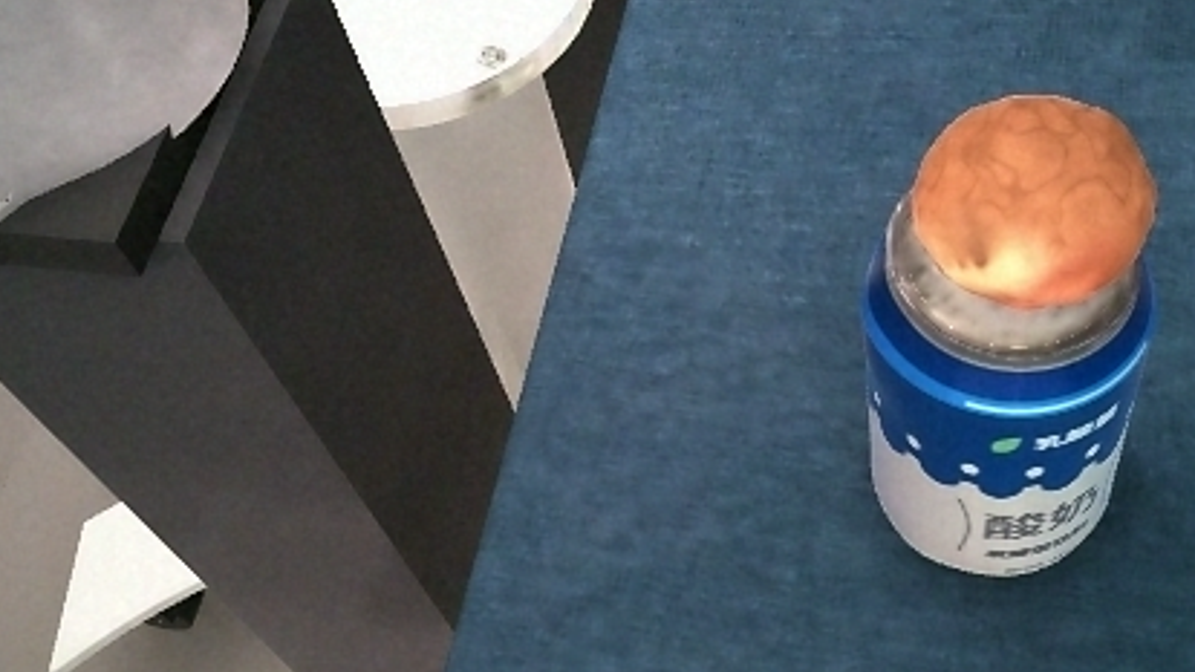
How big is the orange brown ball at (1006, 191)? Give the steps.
Real size ~ 4.7 cm
Endpoints: (921, 163), (1145, 237)
Apparent size = sqrt((1145 - 921)**2 + (237 - 163)**2) = 236 px
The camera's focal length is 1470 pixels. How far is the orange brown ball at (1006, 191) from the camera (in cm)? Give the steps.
Distance from the camera = focal length * real size / apparent size = 1470 * 4.7 / 236 = 29.3 cm
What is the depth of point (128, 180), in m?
0.489
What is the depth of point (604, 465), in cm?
43.2
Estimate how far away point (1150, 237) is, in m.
0.451
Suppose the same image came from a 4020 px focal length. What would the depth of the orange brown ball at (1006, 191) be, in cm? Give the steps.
Distance from the camera = focal length * real size / apparent size = 4020 * 4.7 / 236 = 80.1 cm
